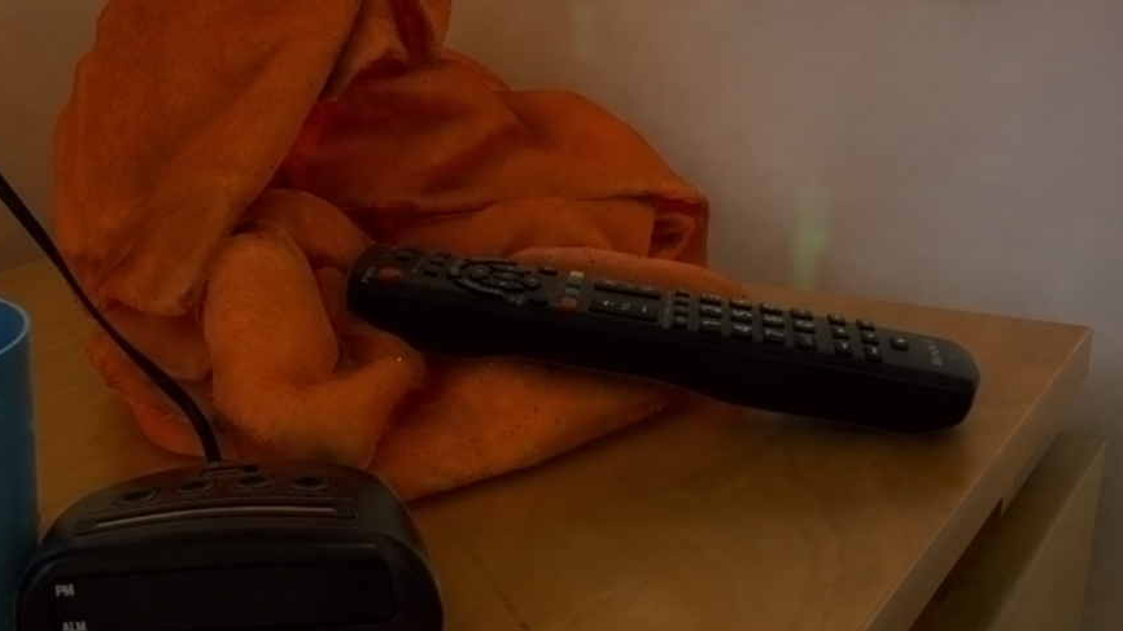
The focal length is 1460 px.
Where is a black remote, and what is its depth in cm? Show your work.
Location: (773, 376)
Edges: (346, 286), (977, 392)
Size in pixels = √((977 - 346)² + (392 - 286)²) = 640 px
Actual size ≈ 20.6 cm
Distance = focal length × actual size / size in pixels = 1460 × 20.6 / 640 = 47.0 cm
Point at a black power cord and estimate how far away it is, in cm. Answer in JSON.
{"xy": [23, 211], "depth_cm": 44.1}
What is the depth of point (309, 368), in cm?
45.5
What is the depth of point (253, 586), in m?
0.344
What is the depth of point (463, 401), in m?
0.475
